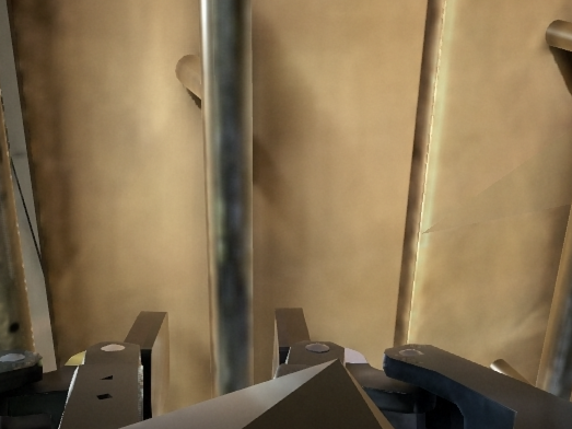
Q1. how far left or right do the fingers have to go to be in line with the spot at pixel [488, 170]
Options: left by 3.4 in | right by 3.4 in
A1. right by 3.4 in

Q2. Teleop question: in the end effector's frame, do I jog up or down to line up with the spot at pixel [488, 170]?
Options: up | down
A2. up

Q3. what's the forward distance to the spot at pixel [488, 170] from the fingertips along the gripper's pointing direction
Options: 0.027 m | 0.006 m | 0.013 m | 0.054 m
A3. 0.054 m

